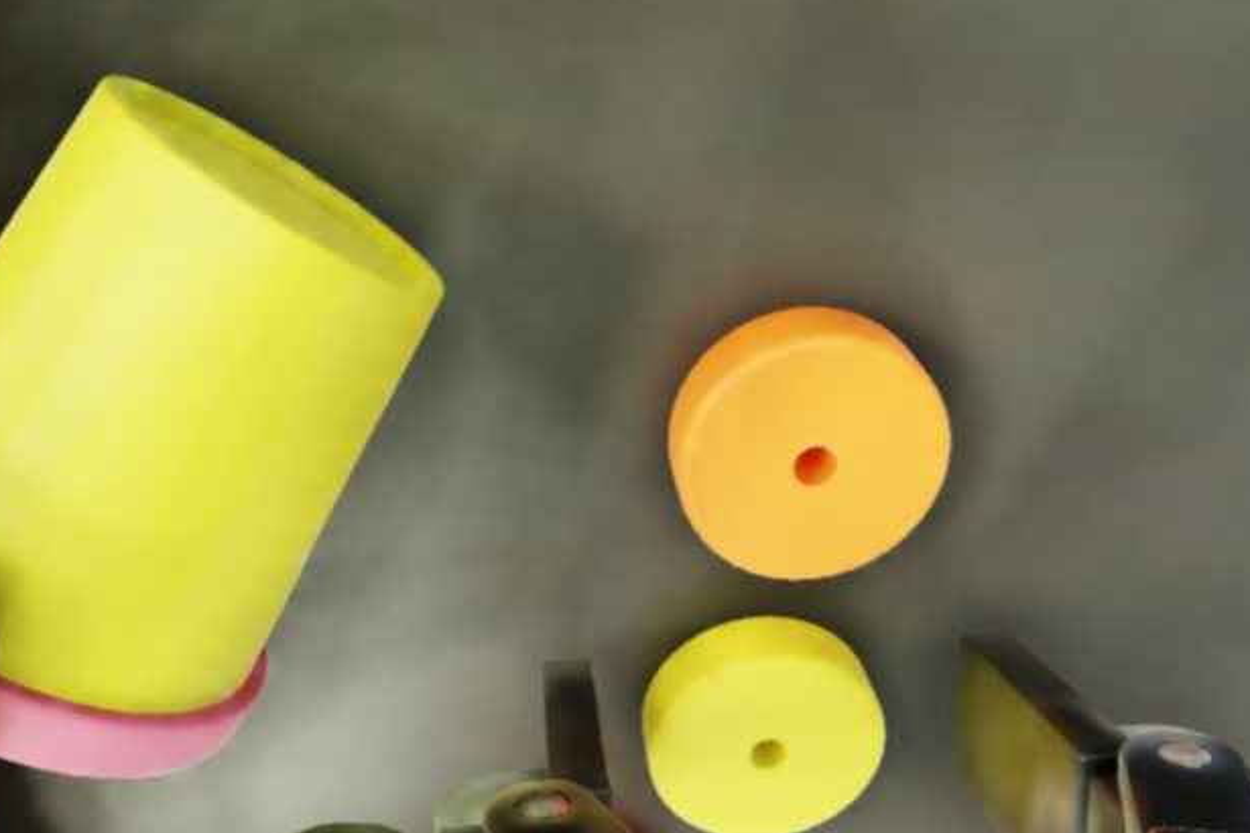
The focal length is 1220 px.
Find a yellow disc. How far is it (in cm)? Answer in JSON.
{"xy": [809, 726], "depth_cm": 17.1}
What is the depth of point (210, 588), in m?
0.119
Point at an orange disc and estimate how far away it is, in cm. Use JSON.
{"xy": [773, 403], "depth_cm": 14.5}
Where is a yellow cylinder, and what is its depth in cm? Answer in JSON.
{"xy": [96, 385], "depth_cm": 10.7}
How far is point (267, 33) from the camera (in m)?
0.131
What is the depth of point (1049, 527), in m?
0.170
